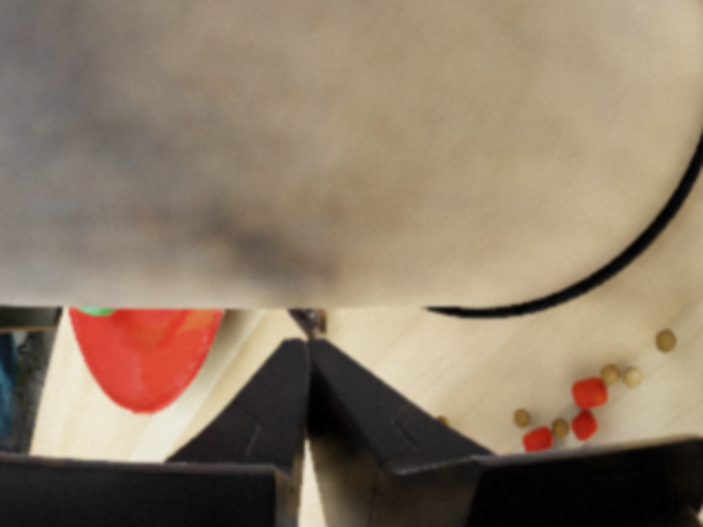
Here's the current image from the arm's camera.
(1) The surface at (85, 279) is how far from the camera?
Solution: The depth is 2.3 inches.
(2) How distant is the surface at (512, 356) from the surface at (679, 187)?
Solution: Around 2.6 inches.
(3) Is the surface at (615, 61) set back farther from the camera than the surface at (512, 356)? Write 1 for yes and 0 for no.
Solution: 0
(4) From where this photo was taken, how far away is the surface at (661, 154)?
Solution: The surface at (661, 154) sits about 3.9 inches away.
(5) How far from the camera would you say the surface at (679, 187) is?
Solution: Around 4.6 inches.
